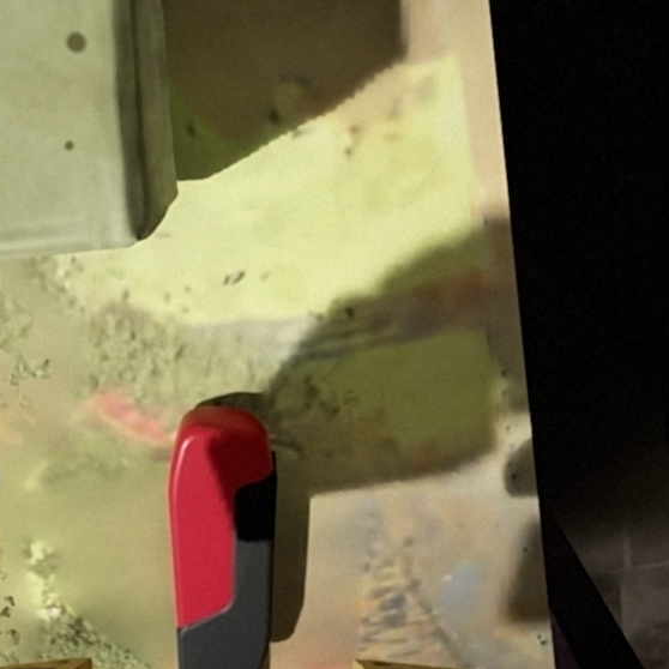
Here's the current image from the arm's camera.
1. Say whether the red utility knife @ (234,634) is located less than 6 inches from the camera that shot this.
No
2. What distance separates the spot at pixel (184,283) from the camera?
9.0 inches
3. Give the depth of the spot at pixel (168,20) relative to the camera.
7.8 inches
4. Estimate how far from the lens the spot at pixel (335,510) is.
10.4 inches
